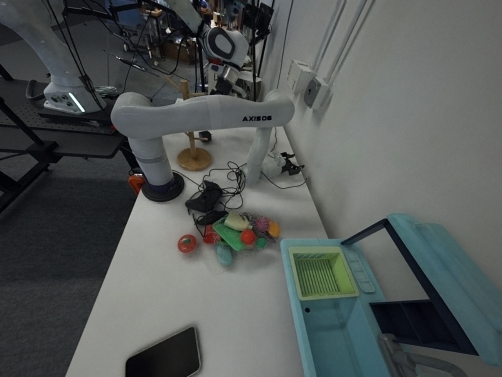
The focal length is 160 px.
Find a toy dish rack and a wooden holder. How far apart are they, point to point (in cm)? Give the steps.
Toy dish rack: at (342, 285), depth: about 47.5 cm
Wooden holder: at (192, 157), depth: about 76.6 cm
Difference across the image: about 72.1 cm
Depth difference = 76.6 - 47.5 = 29.1 cm
Distance = sqrt(difference across the image^2 + depth difference^2) = sqrt(72.1^2 + 29.1^2) = 77.8 cm
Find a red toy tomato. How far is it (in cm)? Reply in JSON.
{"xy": [189, 236], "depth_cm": 50.6}
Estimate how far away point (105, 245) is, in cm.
112.5
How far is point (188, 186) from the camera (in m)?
0.68
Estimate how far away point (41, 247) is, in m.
1.05
